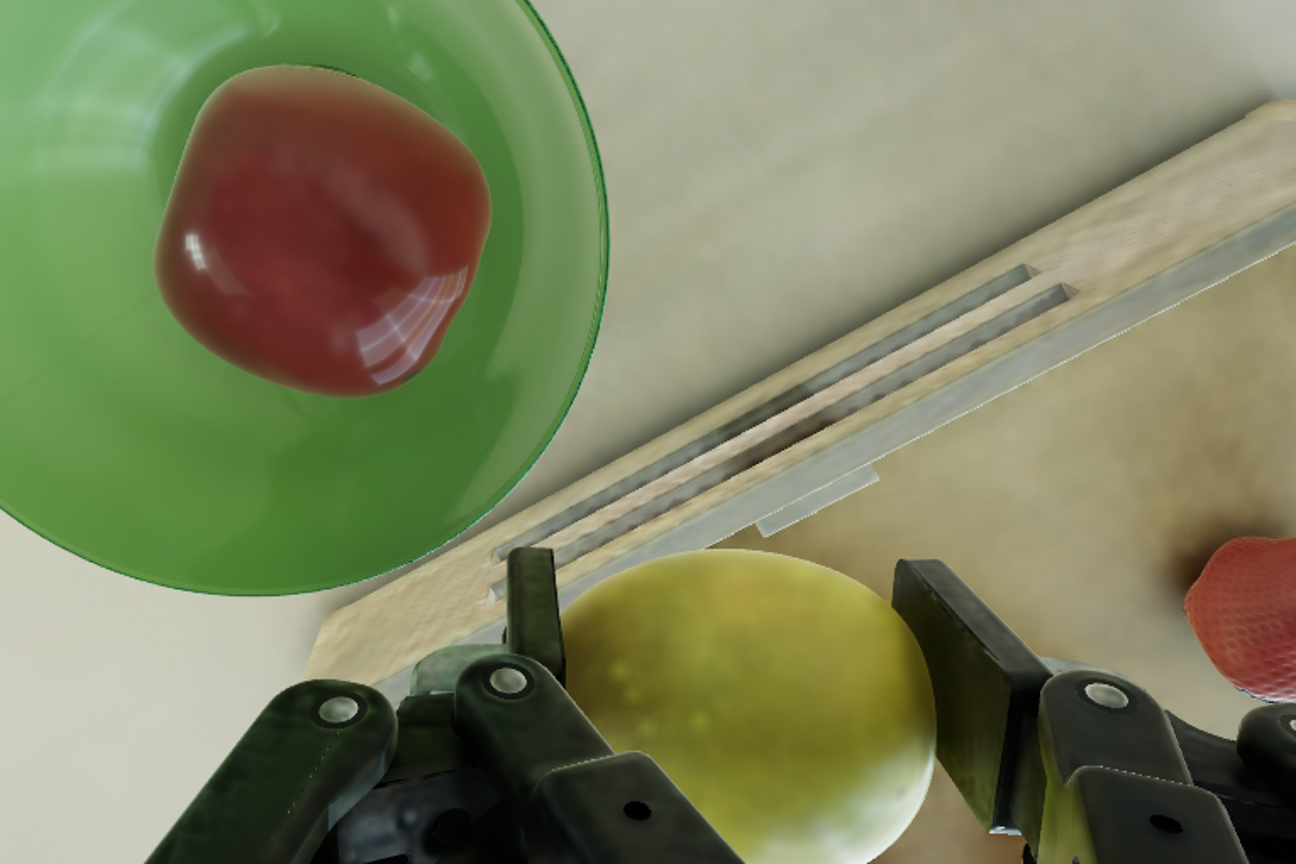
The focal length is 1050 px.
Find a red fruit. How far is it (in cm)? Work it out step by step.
Position in the image: (287, 275)
Edges: (172, 183), (472, 282)
Span in pixels = sqrt((472 - 172)^2 + (282 - 183)^2) = 316 px
Real span ≈ 6.9 cm
Depth = focal length * real span / span in pixels = 1050 * 6.9 / 316 = 22.9 cm
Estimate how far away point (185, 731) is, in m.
0.339
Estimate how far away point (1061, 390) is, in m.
0.289
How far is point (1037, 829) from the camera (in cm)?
12.3
